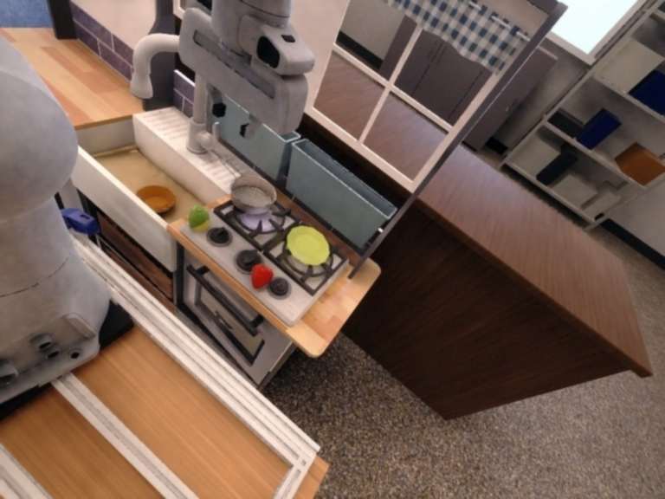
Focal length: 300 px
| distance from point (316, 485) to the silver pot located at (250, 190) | 558 millimetres |
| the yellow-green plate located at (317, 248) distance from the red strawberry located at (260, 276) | 154 millimetres |
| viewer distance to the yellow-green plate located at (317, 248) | 642 millimetres |
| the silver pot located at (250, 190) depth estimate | 675 millimetres |
